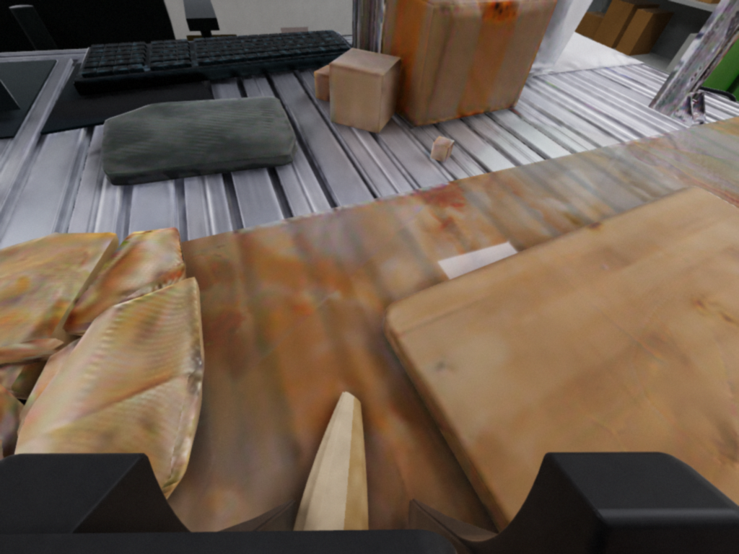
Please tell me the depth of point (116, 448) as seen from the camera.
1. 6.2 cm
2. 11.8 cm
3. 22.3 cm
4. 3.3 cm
2. 11.8 cm
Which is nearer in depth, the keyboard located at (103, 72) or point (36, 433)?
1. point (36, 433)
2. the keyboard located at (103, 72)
1. point (36, 433)
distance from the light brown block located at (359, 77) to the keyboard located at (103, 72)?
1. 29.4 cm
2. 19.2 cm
1. 29.4 cm
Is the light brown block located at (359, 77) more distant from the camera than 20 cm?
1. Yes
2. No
1. Yes
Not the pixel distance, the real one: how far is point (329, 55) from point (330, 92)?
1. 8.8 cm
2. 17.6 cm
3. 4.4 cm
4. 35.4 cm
2. 17.6 cm
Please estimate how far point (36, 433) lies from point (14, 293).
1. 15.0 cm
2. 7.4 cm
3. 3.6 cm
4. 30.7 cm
2. 7.4 cm
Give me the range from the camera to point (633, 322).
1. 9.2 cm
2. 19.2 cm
2. 19.2 cm
